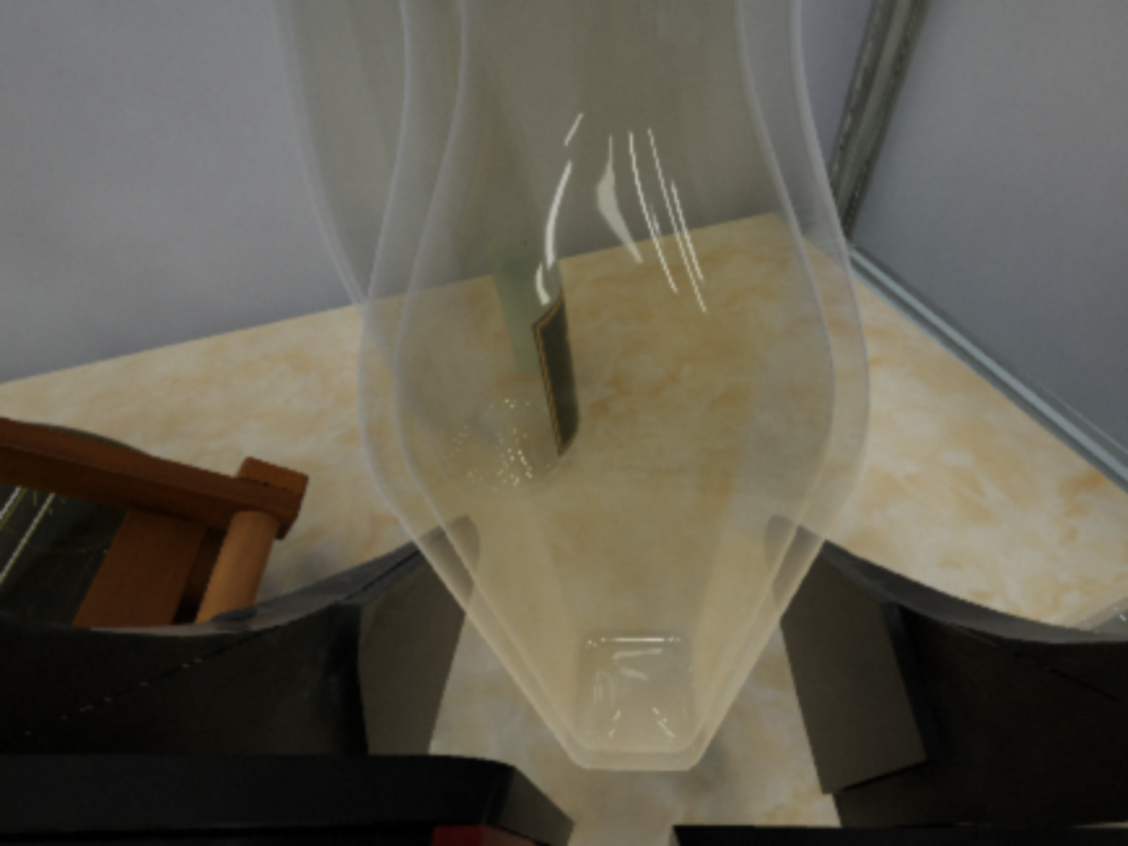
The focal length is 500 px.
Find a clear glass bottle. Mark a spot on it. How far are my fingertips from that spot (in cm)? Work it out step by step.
Where the fingertips would meet: at (622, 508), depth ≈ 14.3 cm
Clear glass bottle: at (589, 242), depth ≈ 3.6 cm
Ahead = object depth − fingertip depth = 3.6 − 14.3 = -10.7 cm
Right of the fingertips ≈ -0.1 cm
Down from the fingertips ≈ -2.3 cm
Straight-line distance = √(ahead² + right² + down²) = √((-10.7)² + (-0.1)² + (-2.3)²) = 10.9 cm
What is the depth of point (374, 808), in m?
0.03
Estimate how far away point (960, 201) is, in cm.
40.6
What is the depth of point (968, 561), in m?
0.25
